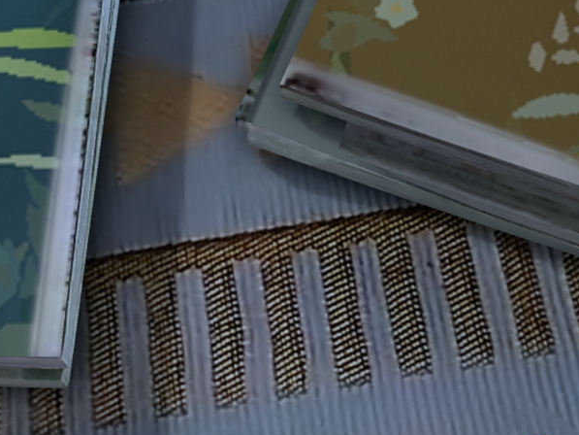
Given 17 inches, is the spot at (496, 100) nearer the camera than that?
Yes

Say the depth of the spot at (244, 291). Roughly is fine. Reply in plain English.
7 inches from the camera.

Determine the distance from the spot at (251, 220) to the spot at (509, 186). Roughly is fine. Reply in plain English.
Somewhere around 2 inches.

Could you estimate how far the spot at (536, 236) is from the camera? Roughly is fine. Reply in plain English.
Approximately 7 inches.

